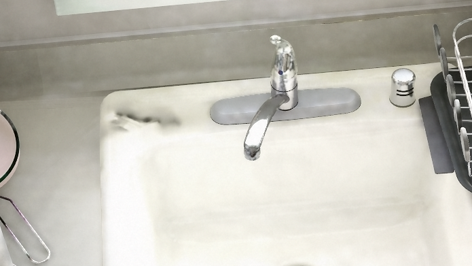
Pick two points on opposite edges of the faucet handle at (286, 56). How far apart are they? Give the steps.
True size ≈ 3.9 cm
Opposite edges: (272, 57), (295, 56)
Size in pixels = √((295 − 272)² + (57 − 56)²) = 23 px
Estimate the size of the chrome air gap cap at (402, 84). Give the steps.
True size ≈ 6.7 cm
Opposite edges: (402, 68), (402, 107)
Size in pixels = 107 − 68 = 39 px
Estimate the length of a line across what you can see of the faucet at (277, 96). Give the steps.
True size ≈ 23.8 cm
Opposite edges: (216, 101), (355, 90)
Size in pixels = √((355 − 216)² + (101 − 90)²) = 139 px
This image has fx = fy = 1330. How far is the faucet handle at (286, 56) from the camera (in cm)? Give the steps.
Depth = focal length × true size / size in pixels = 1330 × 3.9 / 23 = 225.5 cm
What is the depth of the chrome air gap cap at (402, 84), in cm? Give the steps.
Depth = focal length × true size / size in pixels = 1330 × 6.7 / 39 = 228.5 cm
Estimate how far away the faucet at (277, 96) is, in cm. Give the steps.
Depth = focal length × true size / size in pixels = 1330 × 23.8 / 139 = 227.7 cm
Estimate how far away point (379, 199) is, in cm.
233.6
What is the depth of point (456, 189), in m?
2.193
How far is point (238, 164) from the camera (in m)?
2.268
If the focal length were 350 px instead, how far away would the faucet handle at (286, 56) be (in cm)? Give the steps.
Depth = focal length × true size / size in pixels = 350 × 3.9 / 23 = 59.3 cm
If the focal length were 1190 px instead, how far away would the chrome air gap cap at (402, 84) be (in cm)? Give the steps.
Depth = focal length × true size / size in pixels = 1190 × 6.7 / 39 = 204.4 cm
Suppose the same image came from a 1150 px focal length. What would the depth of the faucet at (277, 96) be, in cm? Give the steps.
Depth = focal length × true size / size in pixels = 1150 × 23.8 / 139 = 196.9 cm
